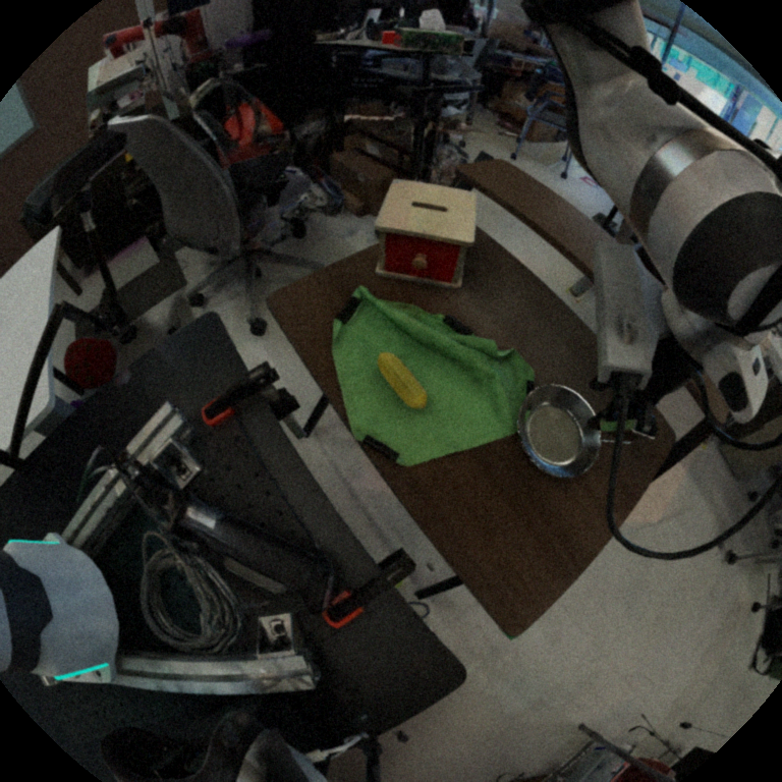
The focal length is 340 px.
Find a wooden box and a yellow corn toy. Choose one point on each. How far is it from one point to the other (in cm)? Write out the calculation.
Wooden box: at (423, 239), depth ~ 46.7 cm
Yellow corn toy: at (392, 365), depth ~ 43.3 cm
Gap across the image ~ 19.9 cm
Depth gap = 46.7 - 43.3 = 3.4 cm
Total distance = sqrt(gap across the image**2 + depth gap**2) = sqrt(19.9**2 + 3.4**2) = 20.2 cm
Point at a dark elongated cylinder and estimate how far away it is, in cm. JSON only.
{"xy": [230, 533], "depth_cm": 27.7}
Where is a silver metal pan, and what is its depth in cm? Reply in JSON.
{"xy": [558, 405], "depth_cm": 45.8}
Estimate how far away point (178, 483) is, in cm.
32.5
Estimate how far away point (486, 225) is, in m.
1.697
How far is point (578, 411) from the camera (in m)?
0.446
